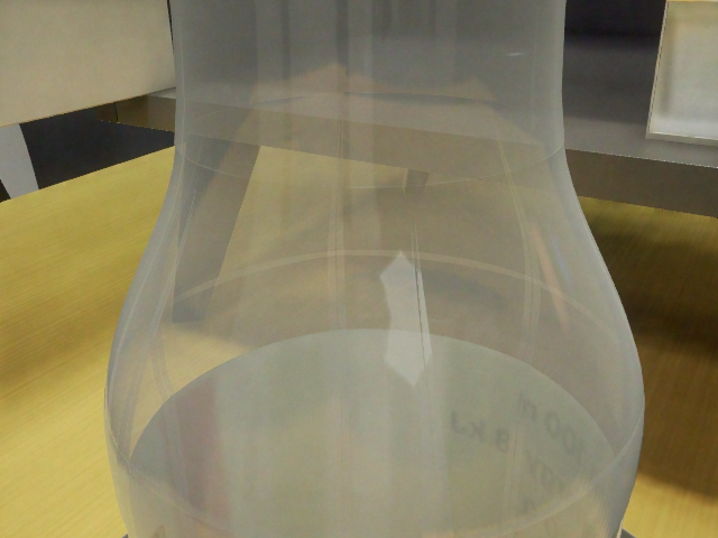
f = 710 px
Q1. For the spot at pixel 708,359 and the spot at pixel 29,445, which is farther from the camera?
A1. the spot at pixel 708,359

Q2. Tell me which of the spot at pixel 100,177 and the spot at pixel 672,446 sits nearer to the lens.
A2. the spot at pixel 672,446

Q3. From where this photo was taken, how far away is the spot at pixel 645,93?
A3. 31.4 cm

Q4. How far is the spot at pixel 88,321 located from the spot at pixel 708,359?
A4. 34.3 cm

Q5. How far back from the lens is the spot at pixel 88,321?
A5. 41.6 cm

